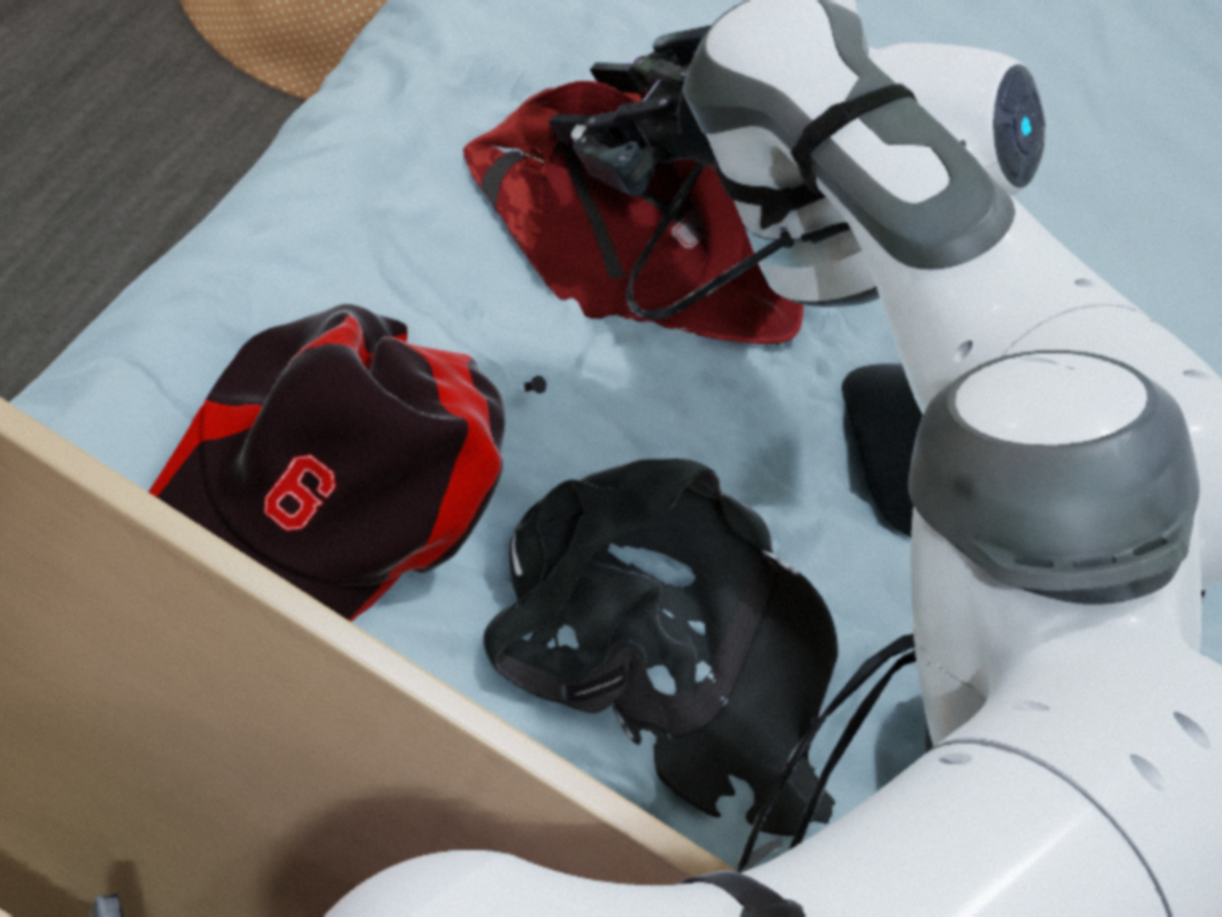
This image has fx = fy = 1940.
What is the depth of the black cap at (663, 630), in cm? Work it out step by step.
True span ≈ 14.6 cm
Endpoints: (612, 707), (748, 506)
Apparent span = √((748 - 612)² + (707 - 506)²) = 243 px
Depth = focal length · true span / apparent span = 1940 · 14.6 / 243 = 116.6 cm
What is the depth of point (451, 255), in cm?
130.9
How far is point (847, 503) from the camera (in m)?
1.32
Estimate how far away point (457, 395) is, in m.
1.09
